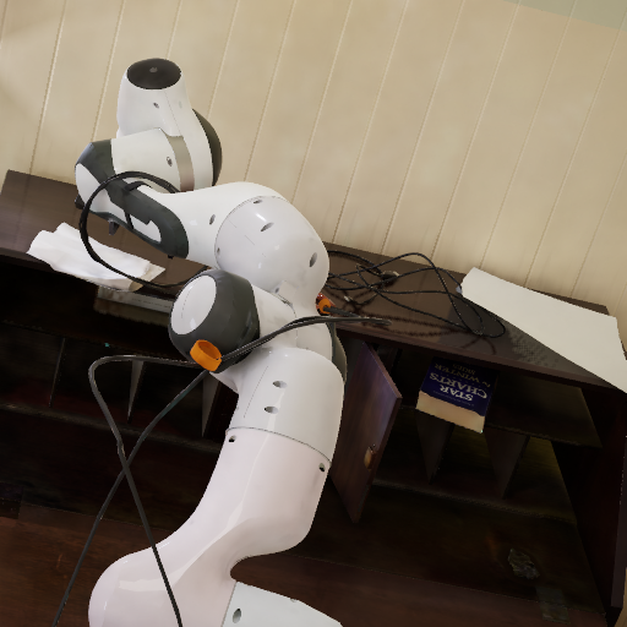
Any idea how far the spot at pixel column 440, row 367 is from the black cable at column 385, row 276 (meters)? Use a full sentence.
The black cable at column 385, row 276 lies at a distance from the spot at pixel column 440, row 367 of about 0.17 m.
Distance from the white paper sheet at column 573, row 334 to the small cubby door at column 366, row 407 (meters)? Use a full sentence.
The small cubby door at column 366, row 407 and the white paper sheet at column 573, row 334 sit about 0.39 m from each other.
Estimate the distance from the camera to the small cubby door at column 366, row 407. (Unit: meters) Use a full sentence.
The small cubby door at column 366, row 407 appears at a camera distance of 2.35 m.
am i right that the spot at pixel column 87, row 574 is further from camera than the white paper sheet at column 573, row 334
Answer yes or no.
No
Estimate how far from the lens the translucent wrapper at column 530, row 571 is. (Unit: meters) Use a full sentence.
From where the picture was taken, the translucent wrapper at column 530, row 571 is about 2.38 m away.
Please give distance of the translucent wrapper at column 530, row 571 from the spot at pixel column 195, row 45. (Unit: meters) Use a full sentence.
A string stretched from the translucent wrapper at column 530, row 571 to the spot at pixel column 195, row 45 would measure 0.94 m.
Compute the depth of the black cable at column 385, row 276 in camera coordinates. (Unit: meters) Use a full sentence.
The black cable at column 385, row 276 is at a depth of 2.52 m.
